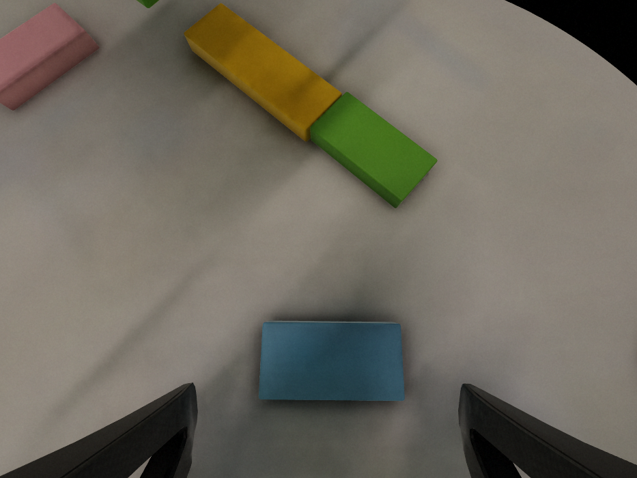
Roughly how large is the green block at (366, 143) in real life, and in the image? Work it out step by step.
Physical span ≈ 6.2 cm
Endpoints: (326, 111), (417, 184)
Apparent span = √((417 − 326)² + (184 − 111)²) = 117 px
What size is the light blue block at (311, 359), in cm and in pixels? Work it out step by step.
Physical span ≈ 6.2 cm
Endpoints: (260, 359), (402, 361)
Apparent span = √((402 − 260)² + (361 − 359)²) = 142 px
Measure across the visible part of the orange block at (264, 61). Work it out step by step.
Physical span ≈ 3.3 cm
Endpoints: (242, 91), (277, 45)
Apparent span = √((277 − 242)² + (91 − 45)²) = 58 px
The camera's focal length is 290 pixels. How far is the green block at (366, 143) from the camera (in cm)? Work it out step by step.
Distance = focal length × physical span ÷ apparent span = 290 × 6.2 ÷ 117 = 15.4 cm
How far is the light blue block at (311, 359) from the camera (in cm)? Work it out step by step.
Distance = focal length × physical span ÷ apparent span = 290 × 6.2 ÷ 142 = 12.7 cm
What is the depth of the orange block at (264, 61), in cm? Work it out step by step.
Distance = focal length × physical span ÷ apparent span = 290 × 3.3 ÷ 58 = 16.5 cm
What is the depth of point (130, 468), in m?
0.061
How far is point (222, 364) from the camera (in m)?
0.136
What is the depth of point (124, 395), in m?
0.132
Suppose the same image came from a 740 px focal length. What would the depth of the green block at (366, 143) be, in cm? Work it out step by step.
Distance = focal length × physical span ÷ apparent span = 740 × 6.2 ÷ 117 = 39.2 cm
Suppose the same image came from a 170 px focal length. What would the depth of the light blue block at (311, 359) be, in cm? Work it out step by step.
Distance = focal length × physical span ÷ apparent span = 170 × 6.2 ÷ 142 = 7.4 cm
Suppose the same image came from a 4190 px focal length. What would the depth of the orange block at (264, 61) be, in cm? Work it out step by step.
Distance = focal length × physical span ÷ apparent span = 4190 × 3.3 ÷ 58 = 238.4 cm
